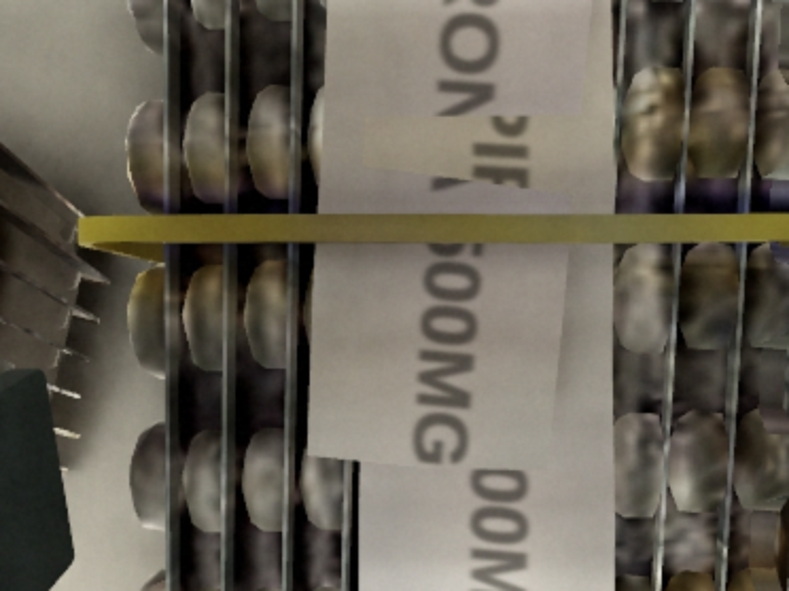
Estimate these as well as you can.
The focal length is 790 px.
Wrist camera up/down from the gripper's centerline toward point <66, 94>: up
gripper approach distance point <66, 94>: 4.3cm
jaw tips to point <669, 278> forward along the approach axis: 0.6cm
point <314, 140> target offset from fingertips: 1.3cm to the left, 3.1cm up, 0.9cm forward
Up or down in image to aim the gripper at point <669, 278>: up
